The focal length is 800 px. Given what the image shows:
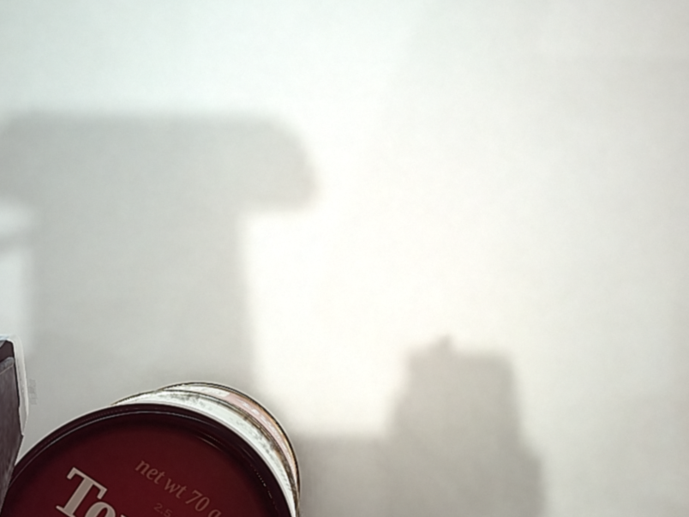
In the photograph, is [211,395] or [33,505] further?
[211,395]

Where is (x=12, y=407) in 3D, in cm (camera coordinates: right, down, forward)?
(-3.4, 1.5, 8.4)

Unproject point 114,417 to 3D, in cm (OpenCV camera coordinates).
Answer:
(-3.8, 2.6, 13.4)

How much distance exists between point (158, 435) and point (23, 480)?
0.022 meters

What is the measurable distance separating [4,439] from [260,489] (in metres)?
0.060

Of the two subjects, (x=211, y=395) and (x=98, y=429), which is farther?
(x=211, y=395)

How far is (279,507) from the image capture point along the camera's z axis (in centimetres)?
13.5

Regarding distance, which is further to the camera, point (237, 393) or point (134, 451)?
point (237, 393)

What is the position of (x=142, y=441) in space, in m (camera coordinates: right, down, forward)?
(-0.034, 0.031, 0.135)

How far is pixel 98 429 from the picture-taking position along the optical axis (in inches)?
5.28

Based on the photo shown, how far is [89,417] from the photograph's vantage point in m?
0.134

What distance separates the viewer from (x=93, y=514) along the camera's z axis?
133 millimetres

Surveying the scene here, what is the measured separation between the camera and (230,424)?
140mm

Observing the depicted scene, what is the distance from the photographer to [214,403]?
16.7cm

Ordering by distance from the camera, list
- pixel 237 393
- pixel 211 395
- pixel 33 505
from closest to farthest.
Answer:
pixel 33 505 < pixel 211 395 < pixel 237 393

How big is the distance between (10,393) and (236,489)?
5.9 cm

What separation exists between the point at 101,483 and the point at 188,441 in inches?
0.60

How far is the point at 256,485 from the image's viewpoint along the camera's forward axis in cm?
13.5

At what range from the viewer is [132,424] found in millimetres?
135

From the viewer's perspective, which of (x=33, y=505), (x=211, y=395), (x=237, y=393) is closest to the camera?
(x=33, y=505)

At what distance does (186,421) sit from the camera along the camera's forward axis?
0.443 ft
